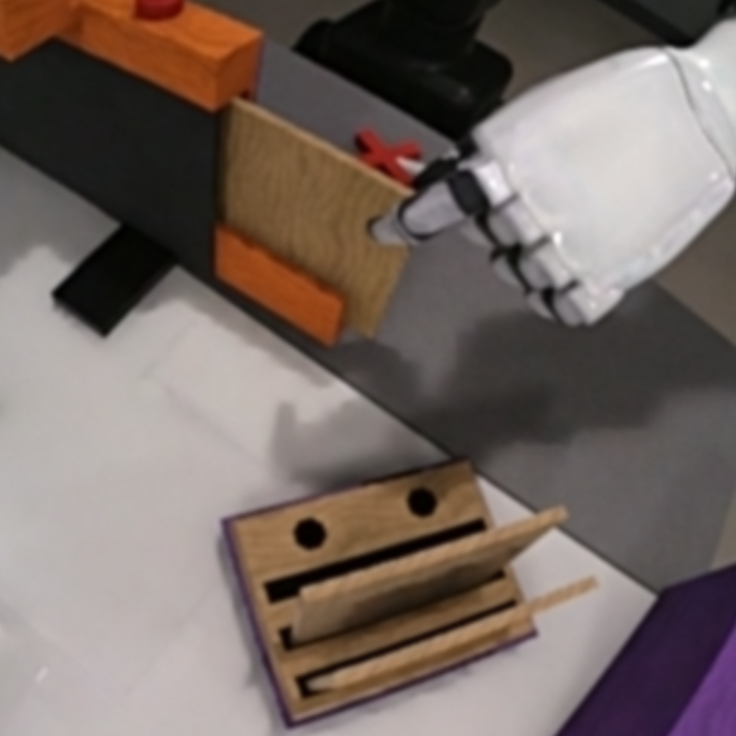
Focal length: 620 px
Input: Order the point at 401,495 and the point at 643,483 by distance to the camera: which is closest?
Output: the point at 401,495
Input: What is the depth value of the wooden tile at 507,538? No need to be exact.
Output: approx. 22 cm
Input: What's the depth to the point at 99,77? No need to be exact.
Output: approx. 30 cm
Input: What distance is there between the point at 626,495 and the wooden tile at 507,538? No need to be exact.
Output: approx. 19 cm
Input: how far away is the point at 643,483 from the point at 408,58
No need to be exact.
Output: approx. 61 cm
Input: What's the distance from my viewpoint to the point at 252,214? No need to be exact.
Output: approx. 33 cm
